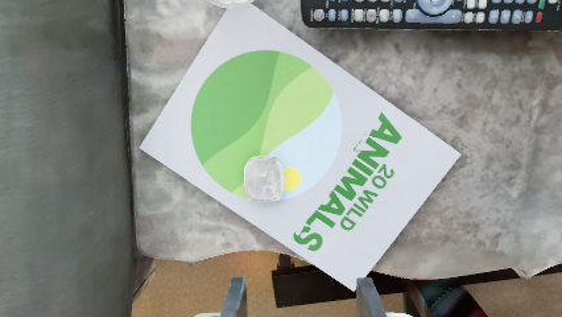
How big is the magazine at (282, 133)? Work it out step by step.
Actual size ~ 22.8 cm
Edges: (187, 70), (410, 219)
Apparent size = sqrt((410 - 187)**2 + (219 - 70)**2) = 268 px
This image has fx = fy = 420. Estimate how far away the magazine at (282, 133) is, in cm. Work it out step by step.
Distance = focal length * actual size / apparent size = 420 * 22.8 / 268 = 35.7 cm
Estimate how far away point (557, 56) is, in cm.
34.9
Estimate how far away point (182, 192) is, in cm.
37.3
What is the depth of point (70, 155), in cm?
28.6
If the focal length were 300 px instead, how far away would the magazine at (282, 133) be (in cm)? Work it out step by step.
Distance = focal length * actual size / apparent size = 300 * 22.8 / 268 = 25.5 cm
